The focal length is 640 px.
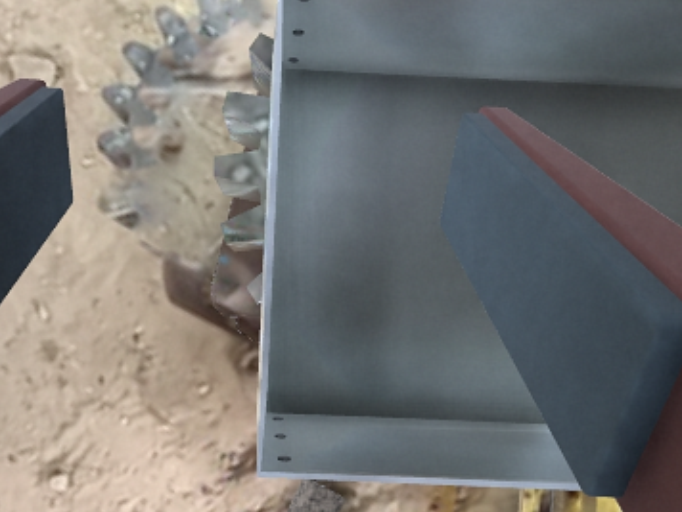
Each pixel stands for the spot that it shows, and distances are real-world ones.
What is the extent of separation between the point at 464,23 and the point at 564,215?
3.07 inches

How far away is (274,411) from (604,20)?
11.0 centimetres

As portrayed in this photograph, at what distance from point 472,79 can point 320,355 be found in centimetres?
7.9

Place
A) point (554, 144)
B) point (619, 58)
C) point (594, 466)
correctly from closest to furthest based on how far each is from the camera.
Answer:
point (594, 466) < point (554, 144) < point (619, 58)

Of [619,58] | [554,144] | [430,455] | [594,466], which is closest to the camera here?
[594,466]

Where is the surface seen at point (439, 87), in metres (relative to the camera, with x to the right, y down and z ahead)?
(0.024, -0.042, 0.166)

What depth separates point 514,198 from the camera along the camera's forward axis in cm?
8.1

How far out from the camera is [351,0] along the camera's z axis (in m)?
0.123

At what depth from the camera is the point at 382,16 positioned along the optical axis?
0.425 ft

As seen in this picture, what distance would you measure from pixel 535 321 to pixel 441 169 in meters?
0.097

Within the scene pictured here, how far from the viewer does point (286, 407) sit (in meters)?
0.158

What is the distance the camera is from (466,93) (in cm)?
16.7

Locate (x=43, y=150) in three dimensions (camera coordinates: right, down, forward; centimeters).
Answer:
(-4.3, -1.5, 8.8)

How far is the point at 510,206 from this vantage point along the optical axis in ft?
0.268

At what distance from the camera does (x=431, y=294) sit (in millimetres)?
164

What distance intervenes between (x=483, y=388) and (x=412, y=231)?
0.141ft

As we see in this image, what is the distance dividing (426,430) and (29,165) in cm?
10.5

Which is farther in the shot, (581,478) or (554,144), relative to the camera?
(554,144)

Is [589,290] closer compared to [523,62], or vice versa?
[589,290]

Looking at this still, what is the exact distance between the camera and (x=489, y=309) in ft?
0.283

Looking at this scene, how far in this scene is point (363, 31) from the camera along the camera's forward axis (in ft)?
0.451

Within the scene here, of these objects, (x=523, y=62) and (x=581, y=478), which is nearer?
(x=581, y=478)

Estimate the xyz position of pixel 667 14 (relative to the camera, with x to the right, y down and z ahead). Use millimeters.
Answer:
(61, -45, 130)
